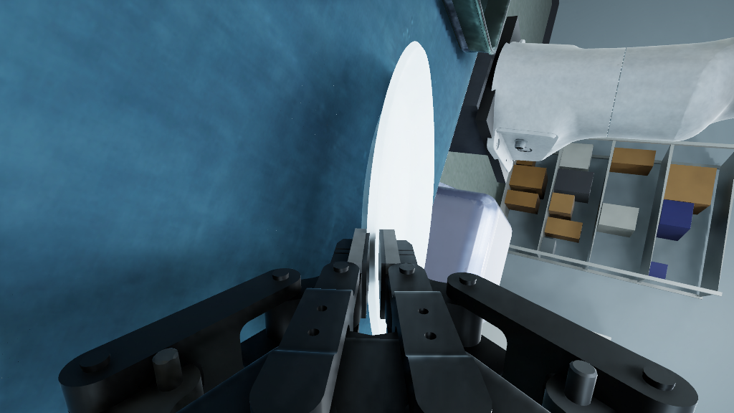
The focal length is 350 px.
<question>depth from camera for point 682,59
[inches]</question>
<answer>Looks like 15.1 in.</answer>
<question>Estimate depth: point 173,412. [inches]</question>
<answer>I'd say 2.8 in.</answer>
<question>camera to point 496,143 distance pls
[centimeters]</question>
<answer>About 50.9 cm.</answer>
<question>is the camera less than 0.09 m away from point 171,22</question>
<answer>no</answer>
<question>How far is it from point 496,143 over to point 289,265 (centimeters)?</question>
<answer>It comes to 39.6 cm.</answer>
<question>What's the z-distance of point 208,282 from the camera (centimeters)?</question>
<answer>17.0 cm or so.</answer>
